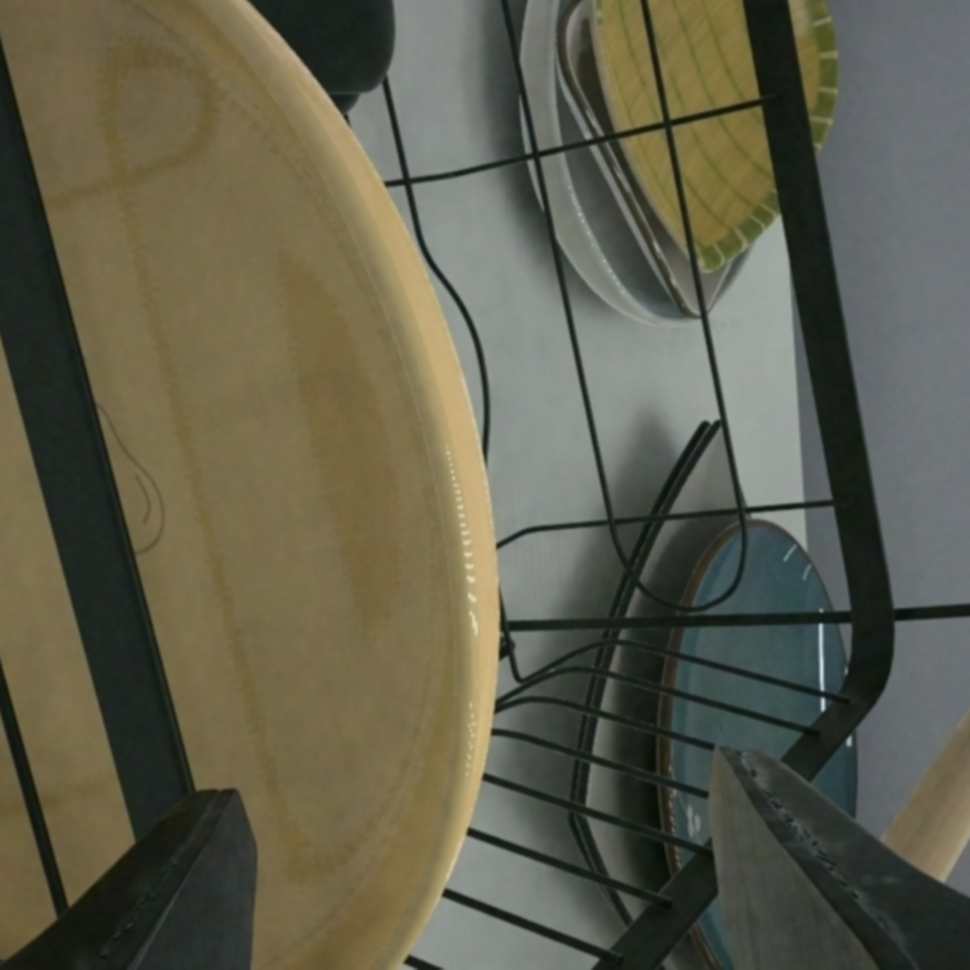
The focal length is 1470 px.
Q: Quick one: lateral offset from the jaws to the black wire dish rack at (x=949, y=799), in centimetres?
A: 12.3 to the right
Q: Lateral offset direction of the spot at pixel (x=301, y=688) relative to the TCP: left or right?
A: left
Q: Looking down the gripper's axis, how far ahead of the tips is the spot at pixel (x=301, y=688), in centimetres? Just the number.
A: 6.9
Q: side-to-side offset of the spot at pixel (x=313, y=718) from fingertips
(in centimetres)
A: 2.7 to the left
